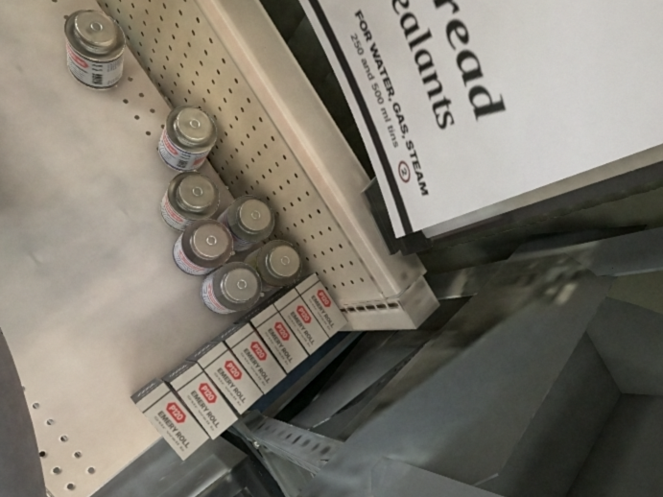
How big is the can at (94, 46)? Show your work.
Actual size ≈ 10.9 cm
Edges: (94, 9), (94, 90)
Size in the image = 90 − 9 = 81 px
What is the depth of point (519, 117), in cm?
36.6
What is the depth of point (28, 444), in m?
0.181
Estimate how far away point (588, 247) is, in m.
0.486
